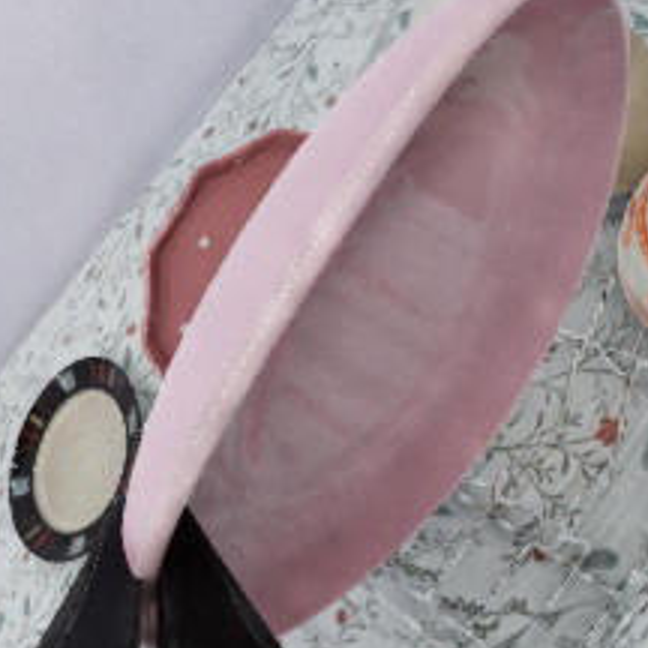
larger camera distance pixel (535, 346) or the pink plate at pixel (292, 376): pixel (535, 346)
lens-to-pixel (451, 157) distance: 13 cm
which farther pixel (580, 583) vs pixel (445, 559): pixel (445, 559)
real distance pixel (451, 157) to the pink plate at pixel (292, 376): 6 cm
pixel (508, 106) → pixel (445, 559) length: 28 cm
pixel (451, 502) camera range: 35 cm
